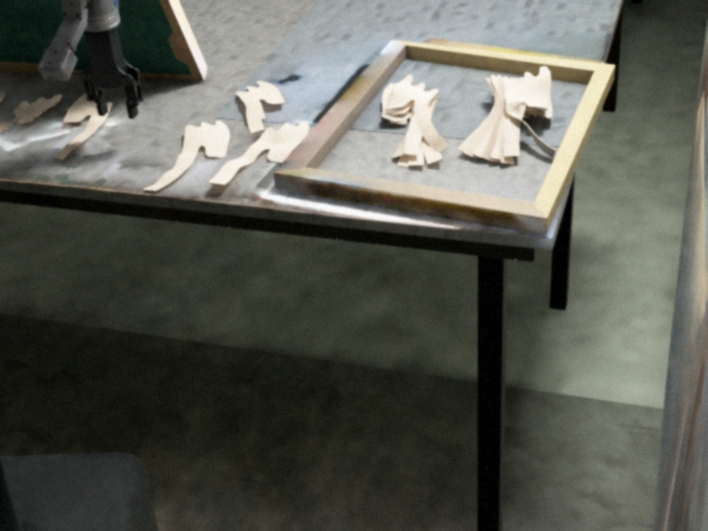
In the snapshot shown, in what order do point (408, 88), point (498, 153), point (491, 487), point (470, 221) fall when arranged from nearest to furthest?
point (470, 221) → point (498, 153) → point (408, 88) → point (491, 487)

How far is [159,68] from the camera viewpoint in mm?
1978

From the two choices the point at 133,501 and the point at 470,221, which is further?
the point at 133,501

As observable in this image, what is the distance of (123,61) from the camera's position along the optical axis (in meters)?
1.715

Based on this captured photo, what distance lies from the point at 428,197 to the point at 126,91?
1.672 feet

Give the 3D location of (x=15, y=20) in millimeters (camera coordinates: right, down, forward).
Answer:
(-578, -418, 1941)

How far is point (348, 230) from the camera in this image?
164.0 centimetres

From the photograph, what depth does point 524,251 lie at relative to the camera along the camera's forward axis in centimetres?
157.2

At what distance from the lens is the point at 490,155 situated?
1.674 meters

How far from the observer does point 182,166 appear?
5.620ft

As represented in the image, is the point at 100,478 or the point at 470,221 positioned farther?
the point at 100,478

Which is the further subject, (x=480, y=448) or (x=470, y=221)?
(x=480, y=448)

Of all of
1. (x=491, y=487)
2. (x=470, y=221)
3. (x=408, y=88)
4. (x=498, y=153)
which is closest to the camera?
(x=470, y=221)

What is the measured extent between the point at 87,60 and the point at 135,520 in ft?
2.631

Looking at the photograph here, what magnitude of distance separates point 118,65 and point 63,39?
0.119 m

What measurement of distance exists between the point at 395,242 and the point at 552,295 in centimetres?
123.8

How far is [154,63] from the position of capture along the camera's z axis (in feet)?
6.456

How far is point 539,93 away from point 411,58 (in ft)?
1.013

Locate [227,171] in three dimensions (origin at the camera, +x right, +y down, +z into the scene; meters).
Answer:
(-0.187, -0.140, 1.680)

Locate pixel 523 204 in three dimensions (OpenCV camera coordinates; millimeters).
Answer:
(226, -82, 1520)

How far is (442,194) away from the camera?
1.553 meters

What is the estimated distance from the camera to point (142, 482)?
2013mm

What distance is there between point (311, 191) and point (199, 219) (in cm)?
19.5
